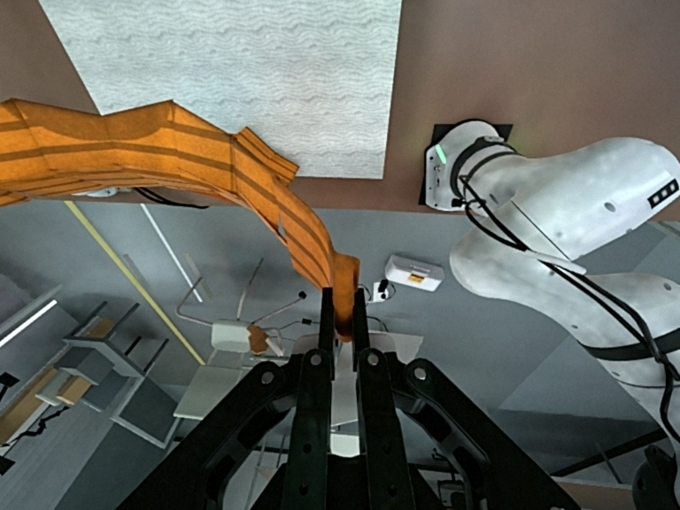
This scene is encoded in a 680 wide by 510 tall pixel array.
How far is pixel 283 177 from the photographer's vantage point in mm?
542

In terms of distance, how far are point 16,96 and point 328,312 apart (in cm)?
104.7

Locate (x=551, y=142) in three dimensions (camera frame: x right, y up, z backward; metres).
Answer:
(0.492, 0.263, -0.569)

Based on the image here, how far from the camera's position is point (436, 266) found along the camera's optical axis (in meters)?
1.755

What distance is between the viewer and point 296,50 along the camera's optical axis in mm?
447

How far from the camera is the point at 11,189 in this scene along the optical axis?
286 millimetres

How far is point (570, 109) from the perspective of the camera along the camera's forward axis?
0.526 m

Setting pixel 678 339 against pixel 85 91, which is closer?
pixel 678 339

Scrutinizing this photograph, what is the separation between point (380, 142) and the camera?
53.1 centimetres

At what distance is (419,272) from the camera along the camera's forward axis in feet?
5.444

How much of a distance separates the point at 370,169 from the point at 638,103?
568 mm

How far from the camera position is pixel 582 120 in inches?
21.16

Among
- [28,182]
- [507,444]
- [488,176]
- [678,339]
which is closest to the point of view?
[507,444]

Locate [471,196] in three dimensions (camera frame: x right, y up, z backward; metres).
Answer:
(0.234, 0.105, -0.434)

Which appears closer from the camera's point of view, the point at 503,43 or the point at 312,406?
the point at 312,406

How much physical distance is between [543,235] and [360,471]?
334 millimetres

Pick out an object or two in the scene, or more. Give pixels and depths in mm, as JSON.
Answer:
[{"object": "white box", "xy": [409, 272], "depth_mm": 1663}]

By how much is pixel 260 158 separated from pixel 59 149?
0.315 meters
